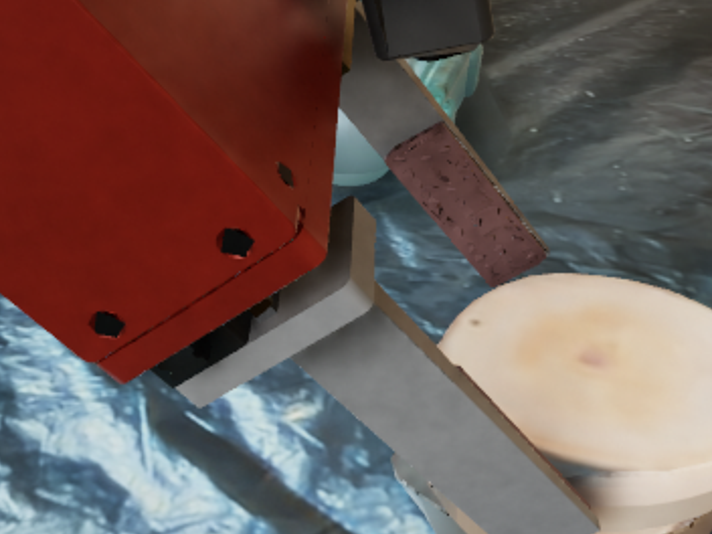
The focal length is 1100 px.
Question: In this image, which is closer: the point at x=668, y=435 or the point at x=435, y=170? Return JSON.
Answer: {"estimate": "point at x=668, y=435"}

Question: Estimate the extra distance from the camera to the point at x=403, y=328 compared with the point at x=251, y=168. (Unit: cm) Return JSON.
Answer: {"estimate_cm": 4.6}

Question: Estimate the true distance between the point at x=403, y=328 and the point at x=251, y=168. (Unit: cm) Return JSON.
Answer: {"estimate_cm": 5.7}

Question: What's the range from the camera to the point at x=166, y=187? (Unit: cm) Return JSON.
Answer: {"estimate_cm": 15.3}

